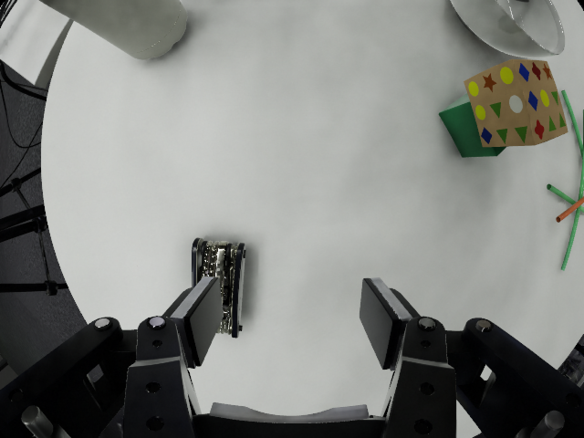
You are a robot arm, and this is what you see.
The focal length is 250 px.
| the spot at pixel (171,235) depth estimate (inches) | 8.2 |
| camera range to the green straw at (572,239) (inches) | 7.7 |
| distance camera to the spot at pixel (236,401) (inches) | 9.7 |
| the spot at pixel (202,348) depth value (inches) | 3.0 |
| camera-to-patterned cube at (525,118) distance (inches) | 3.6 |
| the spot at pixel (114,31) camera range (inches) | 4.4 |
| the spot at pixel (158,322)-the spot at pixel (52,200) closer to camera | spot at pixel (158,322) |
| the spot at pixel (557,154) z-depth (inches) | 7.4 |
